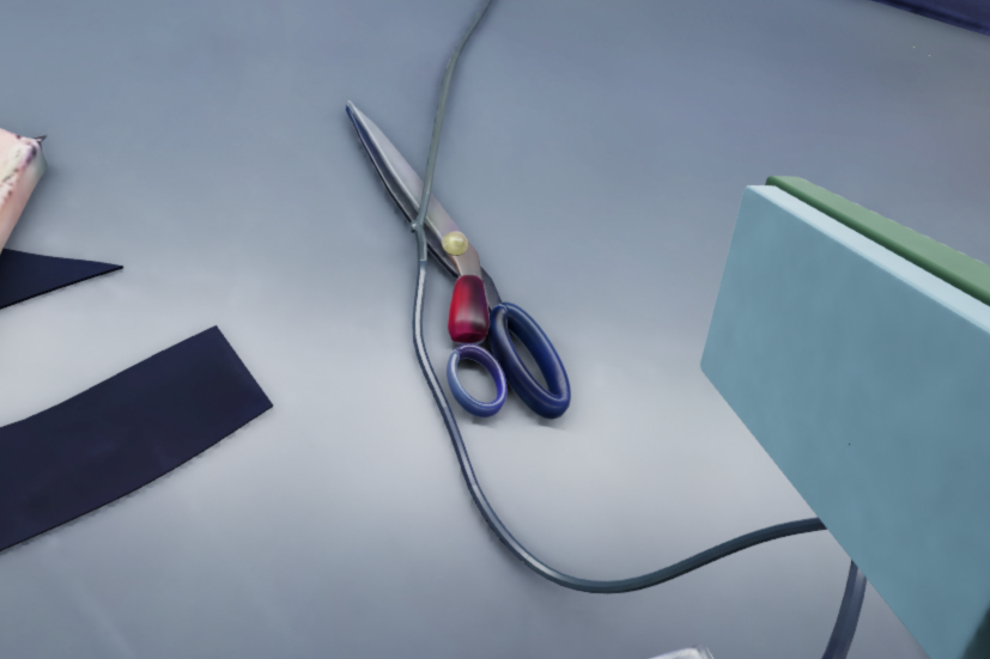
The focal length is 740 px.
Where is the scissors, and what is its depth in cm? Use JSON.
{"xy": [474, 301], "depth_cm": 50.5}
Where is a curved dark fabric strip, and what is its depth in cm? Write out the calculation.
Position in the image: (66, 447)
Endpoints: (15, 422), (56, 527)
Size in the image = √((56 - 15)² + (527 - 422)²) = 113 px
Physical size ≈ 6.6 cm
Distance = focal length · physical size / size in the image = 740 · 6.6 / 113 = 43.2 cm
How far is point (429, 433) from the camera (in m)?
0.481
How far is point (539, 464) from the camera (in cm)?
49.3
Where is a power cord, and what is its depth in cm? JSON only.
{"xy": [524, 557], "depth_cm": 45.1}
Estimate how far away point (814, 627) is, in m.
0.497
